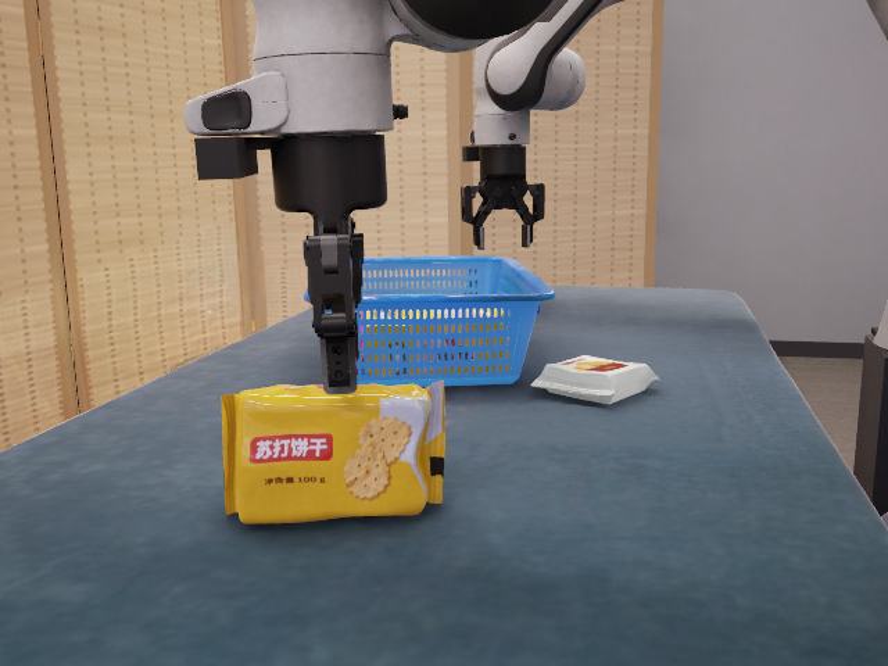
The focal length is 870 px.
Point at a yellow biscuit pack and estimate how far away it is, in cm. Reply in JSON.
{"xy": [336, 464], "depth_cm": 59.3}
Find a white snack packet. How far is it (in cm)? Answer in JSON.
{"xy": [580, 373], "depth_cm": 88.4}
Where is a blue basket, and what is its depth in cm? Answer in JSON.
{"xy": [516, 299], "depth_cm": 89.8}
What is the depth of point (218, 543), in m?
0.576
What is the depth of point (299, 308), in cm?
209.9
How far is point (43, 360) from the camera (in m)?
1.579
